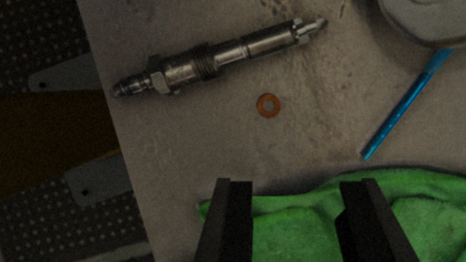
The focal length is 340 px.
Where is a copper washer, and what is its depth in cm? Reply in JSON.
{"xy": [264, 111], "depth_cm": 21.4}
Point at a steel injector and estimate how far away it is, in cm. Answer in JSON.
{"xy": [187, 62], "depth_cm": 19.7}
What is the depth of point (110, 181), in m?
1.053
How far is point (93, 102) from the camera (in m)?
0.784
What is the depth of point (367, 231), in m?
0.095
